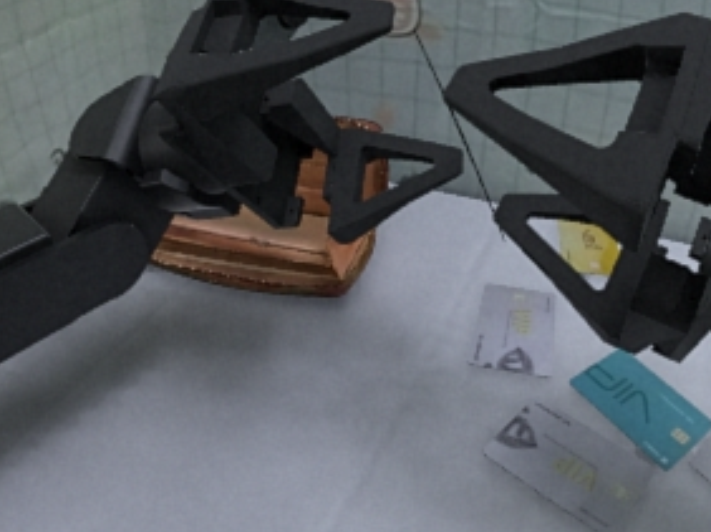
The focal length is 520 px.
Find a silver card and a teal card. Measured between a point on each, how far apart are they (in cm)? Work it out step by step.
Silver card: pixel (518, 341), depth ≈ 32.9 cm
Teal card: pixel (669, 414), depth ≈ 26.5 cm
Offset in the image plane ≈ 9.1 cm
Depth offset = 32.9 - 26.5 = 6.4 cm
Straight-line distance = √(offset in the image plane² + depth offset²) = √(9.1² + 6.4²) = 11.1 cm
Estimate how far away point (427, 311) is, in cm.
36.2
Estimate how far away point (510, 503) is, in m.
0.232
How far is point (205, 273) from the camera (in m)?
0.391
